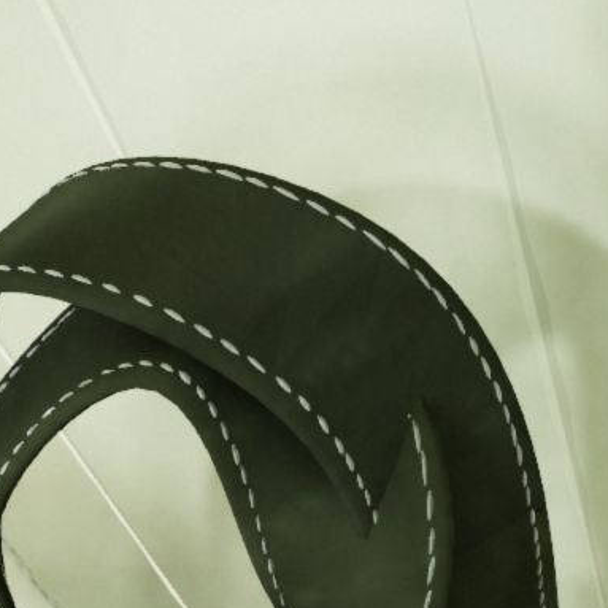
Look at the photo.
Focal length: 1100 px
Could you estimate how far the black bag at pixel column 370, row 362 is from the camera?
0.139 meters.
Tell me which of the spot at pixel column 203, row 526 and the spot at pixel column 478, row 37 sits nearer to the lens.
The spot at pixel column 478, row 37.
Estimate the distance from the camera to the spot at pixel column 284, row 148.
0.216 meters.
